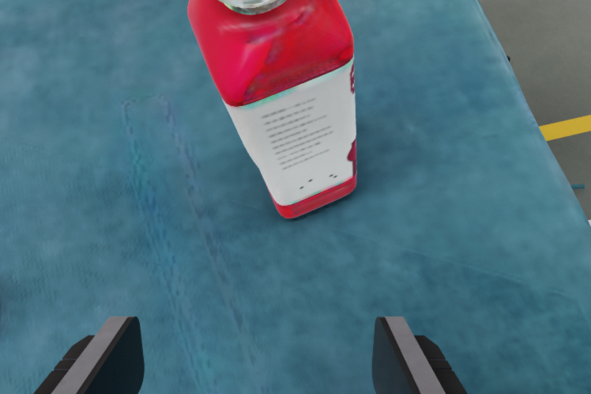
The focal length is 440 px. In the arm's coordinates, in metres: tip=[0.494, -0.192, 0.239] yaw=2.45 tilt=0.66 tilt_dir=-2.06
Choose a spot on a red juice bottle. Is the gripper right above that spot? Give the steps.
Red juice bottle: pixel (279, 67)
Where the gripper would land: (311, 364)
Error right in the image ≈ 0.004 m
Error up in the image ≈ 0.105 m
Image right, in the arm's axes = (cos(yaw), sin(yaw)) = (cos(2.45), sin(2.45)) = (-0.770, 0.638)
Image up, in the arm's axes = (-sin(yaw), cos(yaw)) = (-0.638, -0.770)
Move = error right × image right + error up × image up = 0.004 × (-0.770, 0.638) + 0.105 × (-0.638, -0.770) = (-0.070, -0.078) m
Target = tip + move = (0.494, -0.192) + (-0.070, -0.078) = (0.424, -0.270) m
Distance to move = √((-0.070)² + (-0.078)²) = 0.105 m
Lined up (within 0.02 m)? 0.105 ≥ 0.02, so no
